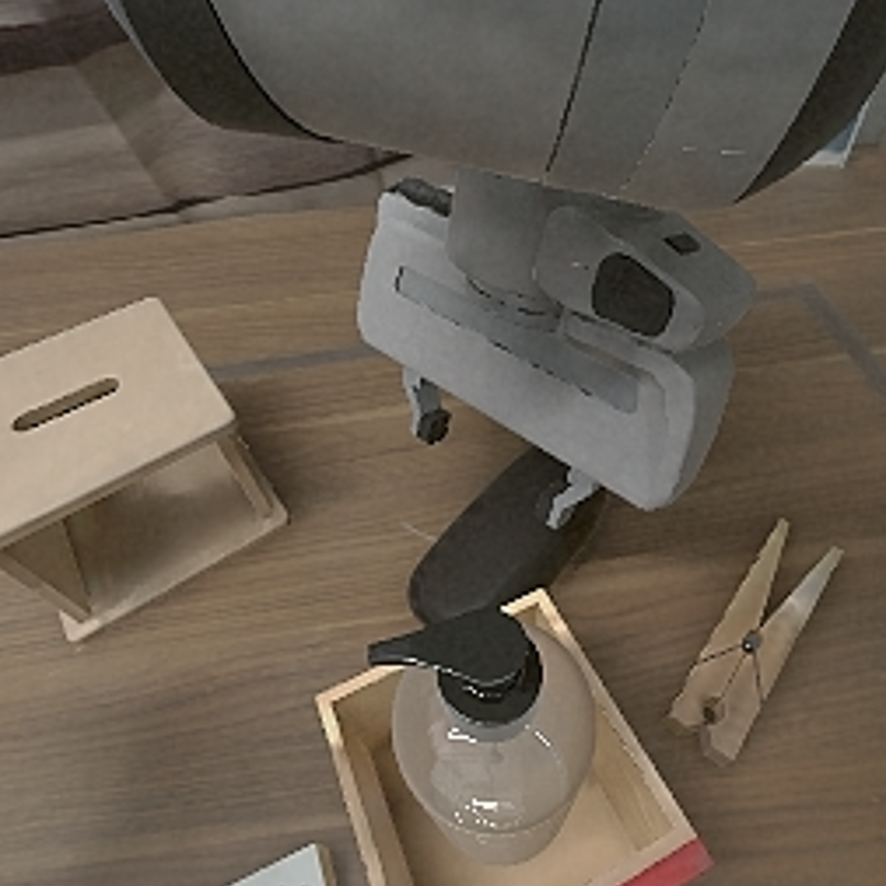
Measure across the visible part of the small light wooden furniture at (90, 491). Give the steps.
Physical size: about 18.2 cm
Opposite edges: (15, 350), (152, 605)
Apparent size = sqrt((152 - 15)^2 + (605 - 350)^2) = 289 px
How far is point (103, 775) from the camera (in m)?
0.317
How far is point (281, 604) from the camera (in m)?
0.374
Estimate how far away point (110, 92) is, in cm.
53.6
